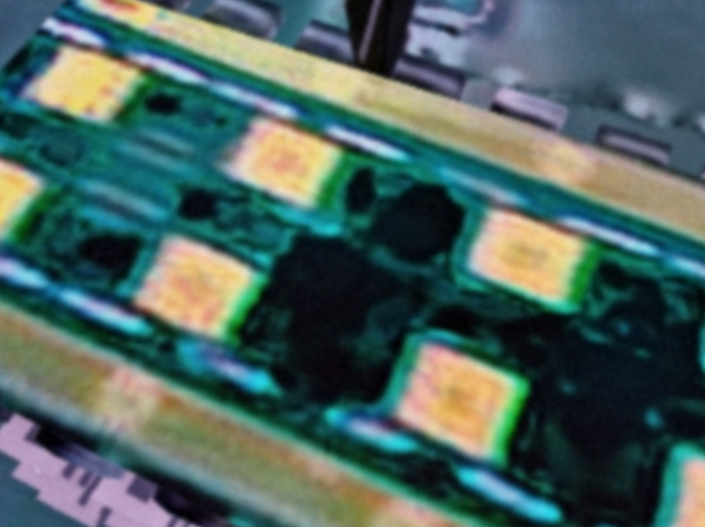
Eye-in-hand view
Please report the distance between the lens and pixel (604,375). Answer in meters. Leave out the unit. 0.119
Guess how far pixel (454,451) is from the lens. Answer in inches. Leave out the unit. 4.4
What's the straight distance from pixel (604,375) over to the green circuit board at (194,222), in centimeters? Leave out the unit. 7.5
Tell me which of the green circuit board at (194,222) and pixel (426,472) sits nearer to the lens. pixel (426,472)
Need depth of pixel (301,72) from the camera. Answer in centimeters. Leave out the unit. 15.5
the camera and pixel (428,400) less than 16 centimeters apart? yes
